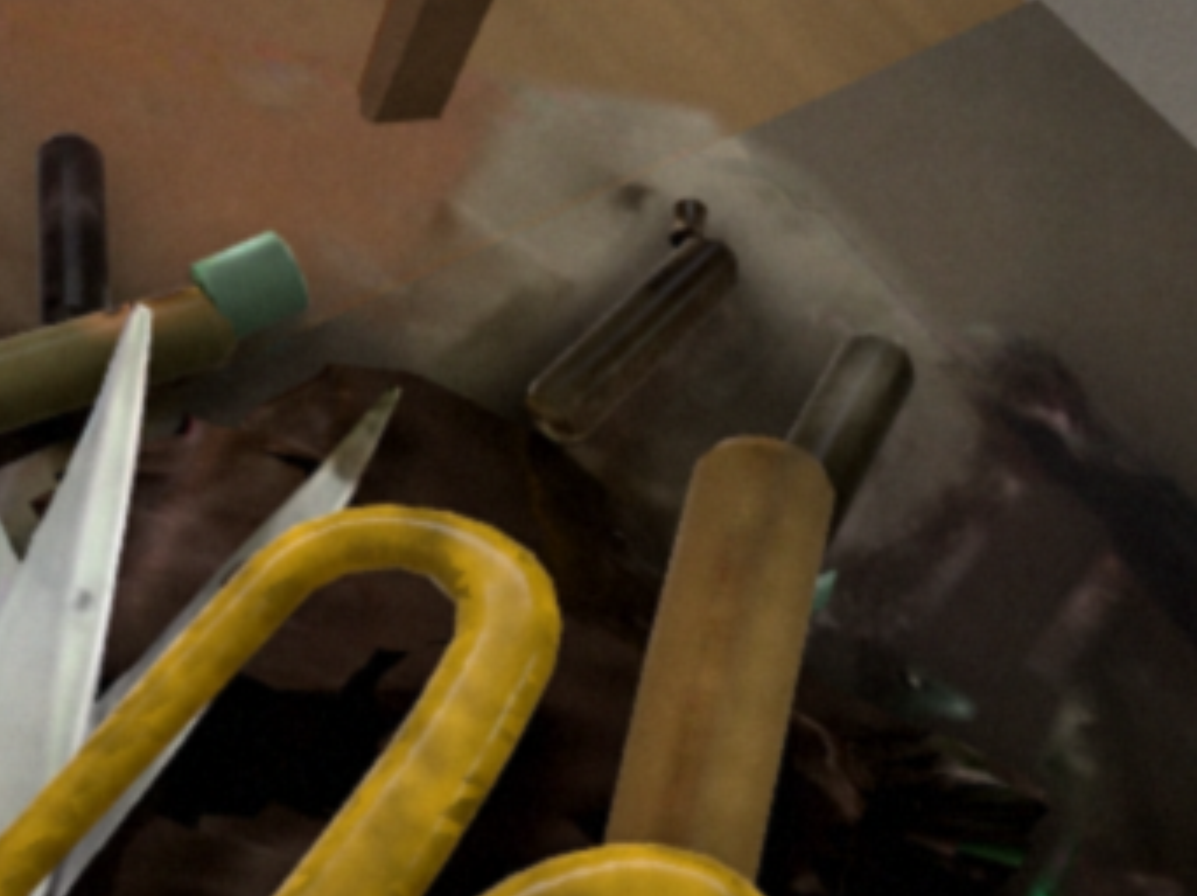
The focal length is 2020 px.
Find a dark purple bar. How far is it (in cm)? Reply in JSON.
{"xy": [64, 197], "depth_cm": 36.0}
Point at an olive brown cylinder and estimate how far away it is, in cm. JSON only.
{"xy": [687, 292], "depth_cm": 36.3}
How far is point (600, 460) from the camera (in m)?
0.358
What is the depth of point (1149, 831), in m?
0.333
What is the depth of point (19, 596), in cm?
27.3
